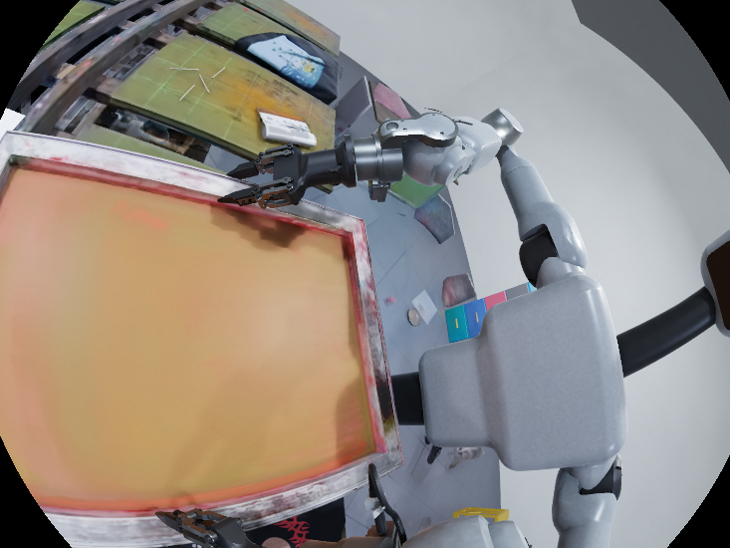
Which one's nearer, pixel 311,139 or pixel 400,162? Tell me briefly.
Pixel 400,162 is nearer.

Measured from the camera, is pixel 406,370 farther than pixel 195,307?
Yes.

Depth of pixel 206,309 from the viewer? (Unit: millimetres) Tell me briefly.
Somewhere near 304 mm.

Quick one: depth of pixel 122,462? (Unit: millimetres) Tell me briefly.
Looks like 161 mm.

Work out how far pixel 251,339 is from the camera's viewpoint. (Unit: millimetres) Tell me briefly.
Roughly 334 mm.

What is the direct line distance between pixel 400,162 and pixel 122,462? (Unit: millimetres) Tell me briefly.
About 490 mm, straight-line.

